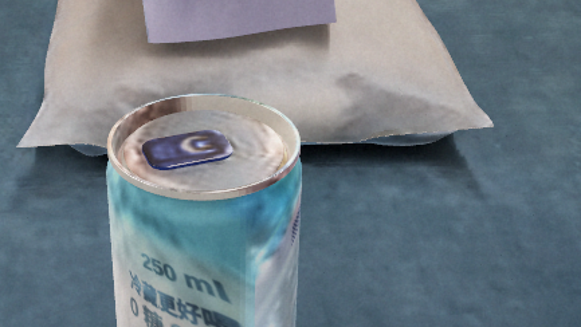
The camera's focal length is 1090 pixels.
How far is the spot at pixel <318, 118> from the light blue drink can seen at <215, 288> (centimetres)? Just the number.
27.0
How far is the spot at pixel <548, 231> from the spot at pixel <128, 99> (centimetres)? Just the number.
21.5
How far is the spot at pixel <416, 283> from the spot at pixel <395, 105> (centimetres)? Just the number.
11.0
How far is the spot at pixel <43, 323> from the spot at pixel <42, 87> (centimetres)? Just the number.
20.8
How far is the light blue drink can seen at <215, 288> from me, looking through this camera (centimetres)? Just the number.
29.4
